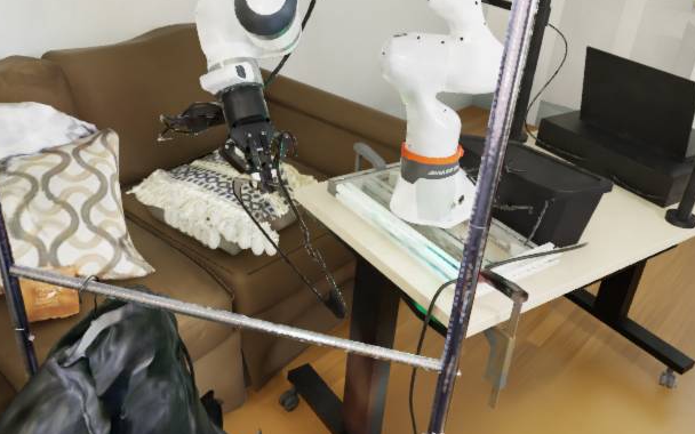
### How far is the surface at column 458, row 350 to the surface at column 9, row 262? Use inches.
27.4

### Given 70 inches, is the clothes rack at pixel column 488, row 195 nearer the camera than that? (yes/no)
Yes.

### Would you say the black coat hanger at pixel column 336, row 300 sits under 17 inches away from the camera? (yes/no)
No.

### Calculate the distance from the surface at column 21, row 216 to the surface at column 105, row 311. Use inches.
21.7

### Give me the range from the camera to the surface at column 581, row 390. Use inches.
84.1

